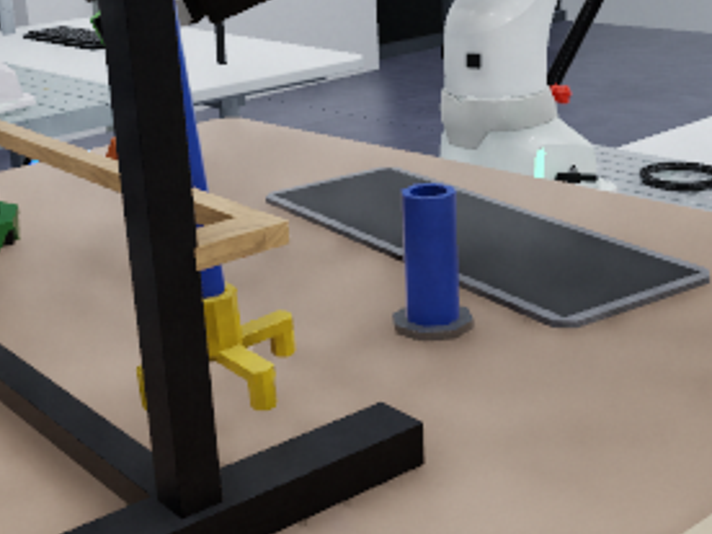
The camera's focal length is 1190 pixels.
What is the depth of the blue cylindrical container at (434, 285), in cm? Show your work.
Real size ~ 9.2 cm
Opposite edges: (433, 183), (433, 340)
Size in pixels = 340 - 183 = 157 px
Distance = focal length * real size / size in pixels = 1190 * 9.2 / 157 = 69.7 cm
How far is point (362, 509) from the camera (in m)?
0.523
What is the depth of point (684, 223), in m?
0.860
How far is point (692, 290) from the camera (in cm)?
73.8
